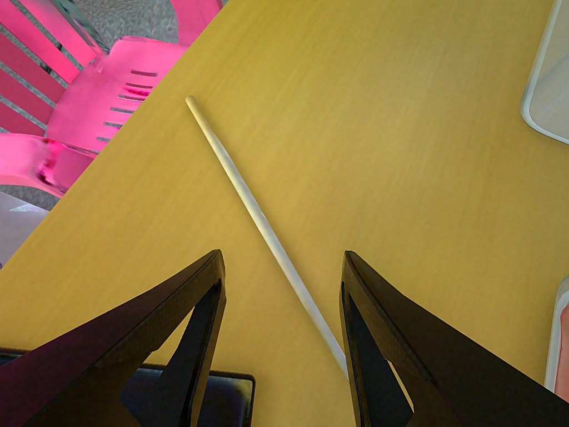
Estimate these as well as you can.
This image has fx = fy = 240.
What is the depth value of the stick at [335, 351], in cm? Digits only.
12.3
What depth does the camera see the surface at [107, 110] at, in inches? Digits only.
19.8
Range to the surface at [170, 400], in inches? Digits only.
2.8
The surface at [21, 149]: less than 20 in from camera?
yep
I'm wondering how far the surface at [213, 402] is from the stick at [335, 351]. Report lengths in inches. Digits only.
2.5
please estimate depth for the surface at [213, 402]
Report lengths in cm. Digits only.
11.3
